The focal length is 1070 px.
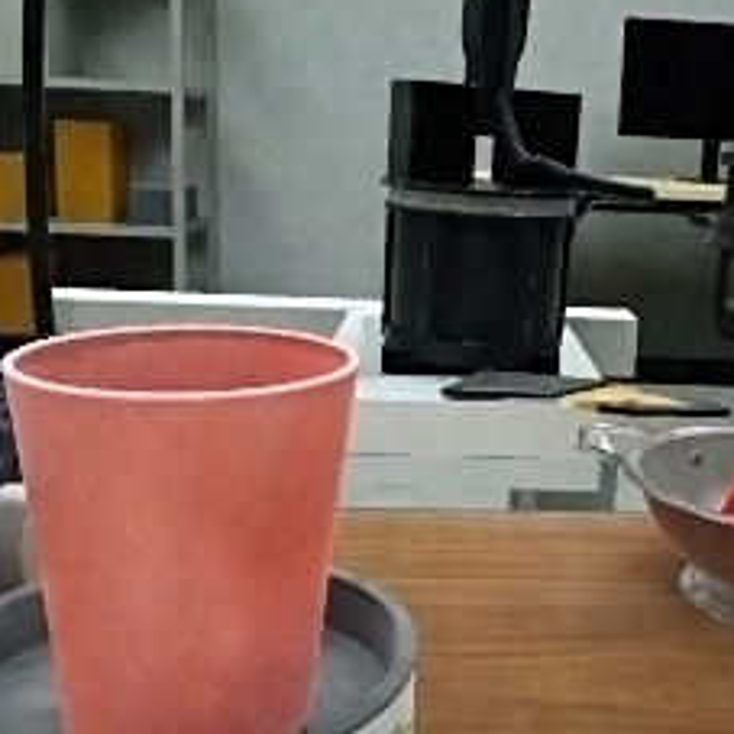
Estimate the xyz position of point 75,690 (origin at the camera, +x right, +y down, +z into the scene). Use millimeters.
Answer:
(-34, 39, 138)

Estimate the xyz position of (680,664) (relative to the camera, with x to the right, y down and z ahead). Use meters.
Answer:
(0.077, 0.073, 0.256)

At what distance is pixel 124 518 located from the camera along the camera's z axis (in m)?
0.13

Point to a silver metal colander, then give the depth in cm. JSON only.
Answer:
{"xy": [719, 573], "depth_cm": 27.0}

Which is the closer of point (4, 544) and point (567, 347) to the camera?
point (4, 544)

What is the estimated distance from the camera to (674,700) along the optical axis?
0.786 ft

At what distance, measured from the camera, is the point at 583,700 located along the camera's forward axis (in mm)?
241

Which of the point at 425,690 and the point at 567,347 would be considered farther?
the point at 567,347

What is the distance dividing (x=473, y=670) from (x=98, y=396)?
0.16 meters

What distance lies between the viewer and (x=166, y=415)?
0.12 meters

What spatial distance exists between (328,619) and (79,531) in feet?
0.20

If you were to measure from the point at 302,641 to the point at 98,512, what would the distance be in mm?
32

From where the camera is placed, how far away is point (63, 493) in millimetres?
129

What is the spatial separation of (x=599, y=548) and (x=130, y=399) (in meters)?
0.24

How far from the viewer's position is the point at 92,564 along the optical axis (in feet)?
0.43

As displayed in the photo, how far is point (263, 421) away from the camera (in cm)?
12.5

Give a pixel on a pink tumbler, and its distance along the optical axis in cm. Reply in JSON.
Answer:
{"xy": [208, 622], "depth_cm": 13.1}

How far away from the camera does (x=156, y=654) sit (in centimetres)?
13.2
